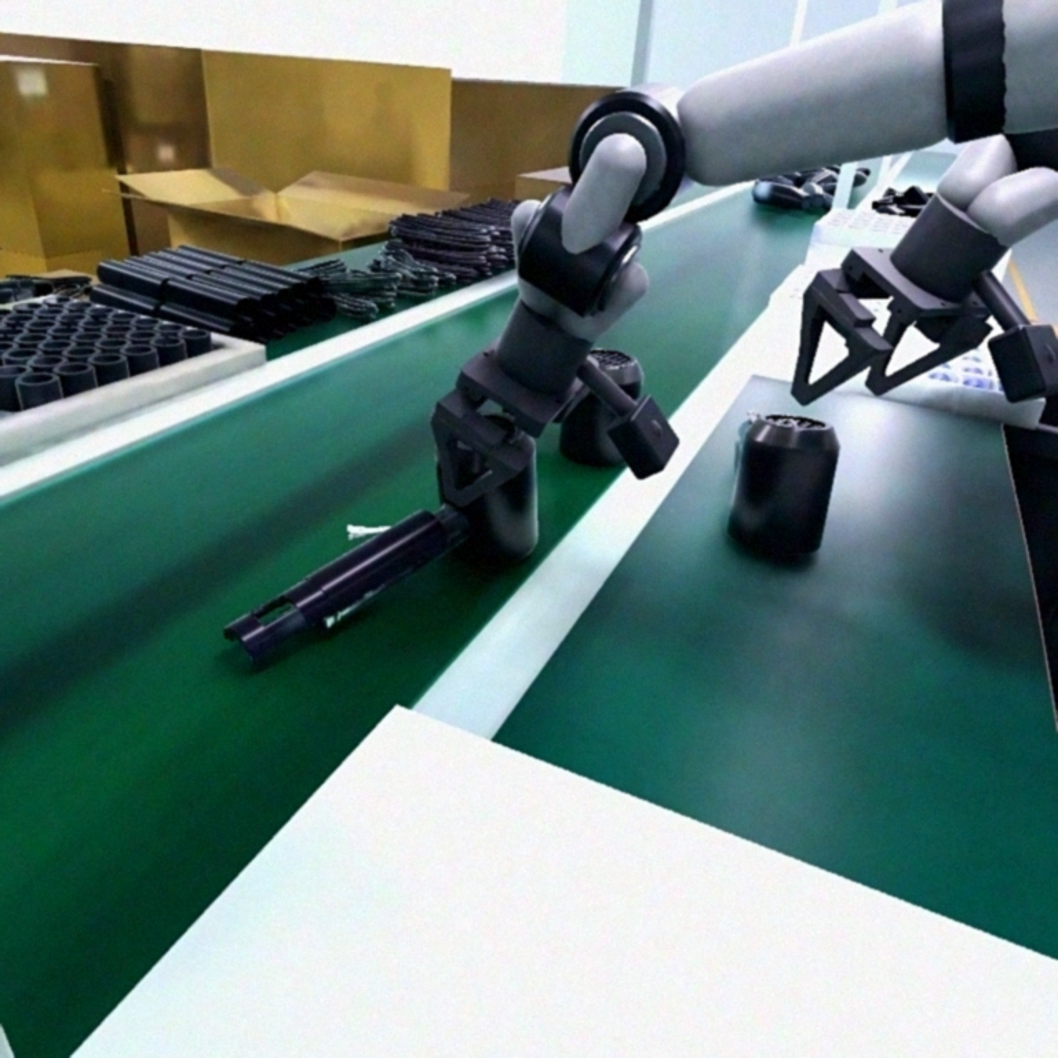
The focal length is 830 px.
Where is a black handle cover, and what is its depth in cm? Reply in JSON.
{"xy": [402, 536], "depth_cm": 56.6}
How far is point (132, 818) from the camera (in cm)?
40.3
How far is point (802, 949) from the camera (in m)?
0.205
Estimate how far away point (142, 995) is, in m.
0.183
